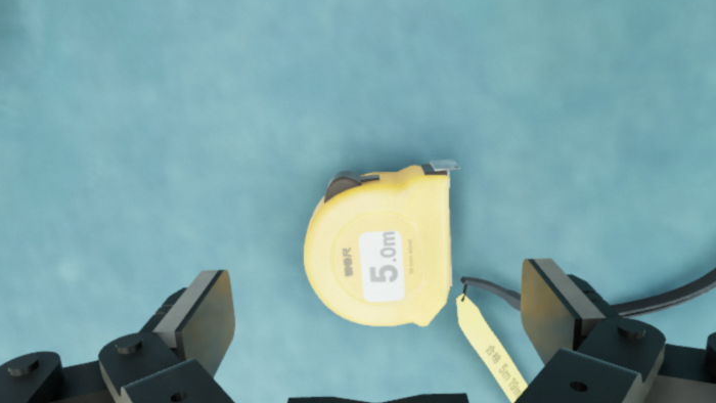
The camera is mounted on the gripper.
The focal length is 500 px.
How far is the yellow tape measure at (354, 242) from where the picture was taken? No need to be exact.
about 20 cm
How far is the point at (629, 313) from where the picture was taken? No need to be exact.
about 23 cm
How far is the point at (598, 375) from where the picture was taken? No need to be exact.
about 8 cm
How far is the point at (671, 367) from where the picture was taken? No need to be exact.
about 9 cm
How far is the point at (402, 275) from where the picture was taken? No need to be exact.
about 20 cm
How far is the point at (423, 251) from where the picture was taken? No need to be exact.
about 20 cm
